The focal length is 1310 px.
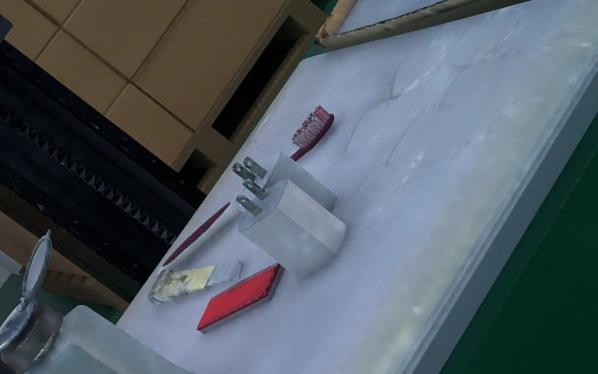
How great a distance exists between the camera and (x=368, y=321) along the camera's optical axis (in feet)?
2.147

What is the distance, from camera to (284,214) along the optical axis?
729mm

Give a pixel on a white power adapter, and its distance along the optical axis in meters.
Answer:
(311, 230), 0.735 meters

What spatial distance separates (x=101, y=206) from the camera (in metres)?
1.452

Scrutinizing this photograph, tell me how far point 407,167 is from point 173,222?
787 mm

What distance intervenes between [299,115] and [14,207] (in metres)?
0.528

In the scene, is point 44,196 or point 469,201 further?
point 44,196

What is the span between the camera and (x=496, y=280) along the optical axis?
63.0 centimetres

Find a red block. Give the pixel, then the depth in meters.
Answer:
(233, 305), 0.800 meters

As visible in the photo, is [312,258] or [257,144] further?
[257,144]

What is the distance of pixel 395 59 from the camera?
876 mm

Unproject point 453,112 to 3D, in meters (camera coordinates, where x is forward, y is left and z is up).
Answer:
(0.738, -0.087, 0.042)

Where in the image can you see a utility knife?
(167, 291)

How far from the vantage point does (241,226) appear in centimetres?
75.1

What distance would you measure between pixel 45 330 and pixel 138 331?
0.795 feet

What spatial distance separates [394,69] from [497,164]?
21.6cm

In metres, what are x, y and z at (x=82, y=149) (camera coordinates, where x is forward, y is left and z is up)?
(1.459, 0.242, 0.042)

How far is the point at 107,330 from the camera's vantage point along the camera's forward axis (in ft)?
2.386

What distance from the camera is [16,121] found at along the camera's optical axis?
138.9 cm

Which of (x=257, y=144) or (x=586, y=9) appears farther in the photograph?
(x=257, y=144)
